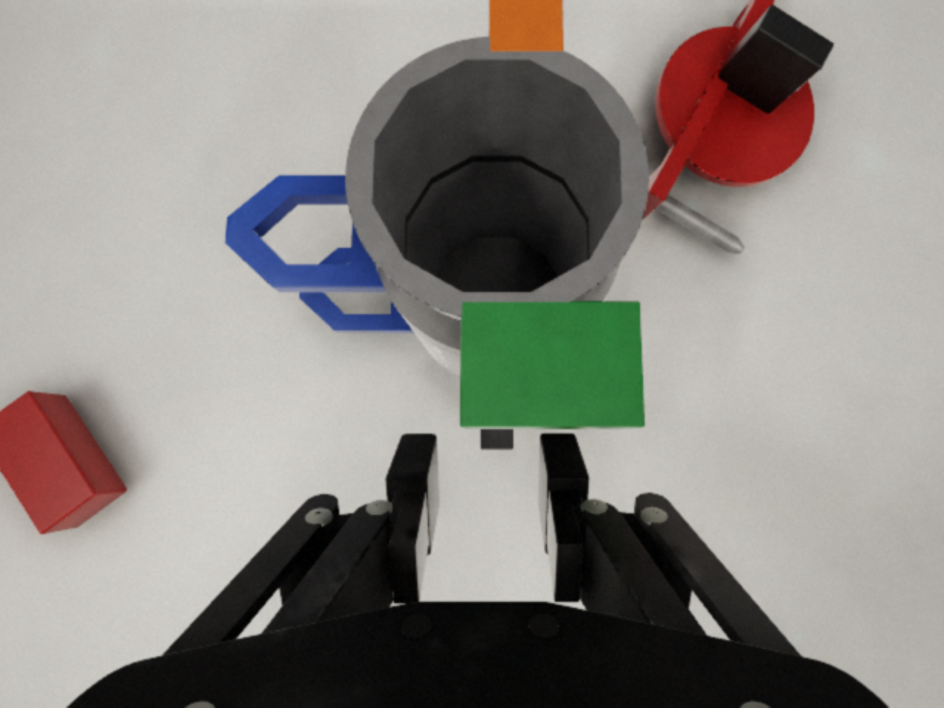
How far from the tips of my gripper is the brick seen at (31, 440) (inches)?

5.8

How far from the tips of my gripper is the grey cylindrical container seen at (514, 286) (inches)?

3.1

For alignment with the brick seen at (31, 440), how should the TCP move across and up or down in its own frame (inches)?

left by 5.5, down by 0.7

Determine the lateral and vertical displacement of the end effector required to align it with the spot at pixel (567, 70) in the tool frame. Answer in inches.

right by 0.6, up by 3.2

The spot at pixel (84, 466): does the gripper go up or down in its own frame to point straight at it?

down

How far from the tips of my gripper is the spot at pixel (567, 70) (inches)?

3.2

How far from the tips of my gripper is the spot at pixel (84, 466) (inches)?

5.2

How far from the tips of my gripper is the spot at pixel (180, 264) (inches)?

5.6

